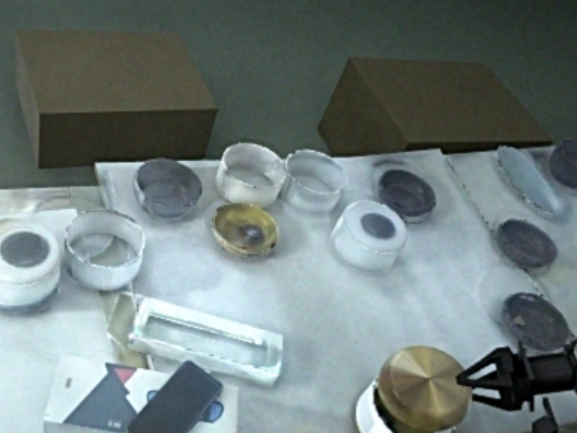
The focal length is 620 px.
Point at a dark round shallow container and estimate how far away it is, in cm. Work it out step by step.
Position in the image: (412, 191)
Endpoints: (378, 180), (432, 207)
Apparent span = √((432 − 378)² + (207 − 180)²) = 60 px
True span ≈ 14.1 cm
Depth = focal length × true span / apparent span = 620 × 14.1 / 60 = 145.7 cm
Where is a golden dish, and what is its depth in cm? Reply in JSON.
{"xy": [247, 227], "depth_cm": 128.2}
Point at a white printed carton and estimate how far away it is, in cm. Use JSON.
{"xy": [83, 412], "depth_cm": 85.1}
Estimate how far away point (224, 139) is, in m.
2.064
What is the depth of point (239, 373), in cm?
104.8
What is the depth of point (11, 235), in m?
1.005
